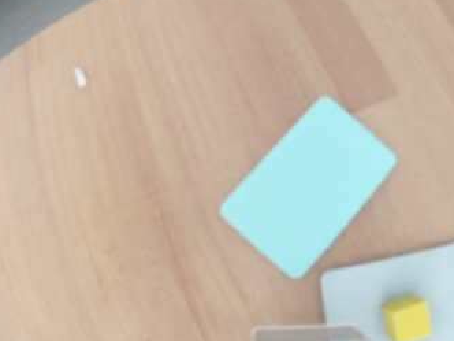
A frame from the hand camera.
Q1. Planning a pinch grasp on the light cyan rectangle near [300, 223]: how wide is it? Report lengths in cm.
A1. 6.9 cm

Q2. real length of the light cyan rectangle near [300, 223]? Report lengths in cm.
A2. 11.0 cm

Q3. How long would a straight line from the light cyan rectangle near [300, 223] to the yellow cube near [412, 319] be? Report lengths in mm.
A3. 95 mm

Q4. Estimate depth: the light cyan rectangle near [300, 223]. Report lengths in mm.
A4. 208 mm

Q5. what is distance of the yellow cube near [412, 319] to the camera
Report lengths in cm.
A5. 17.3 cm

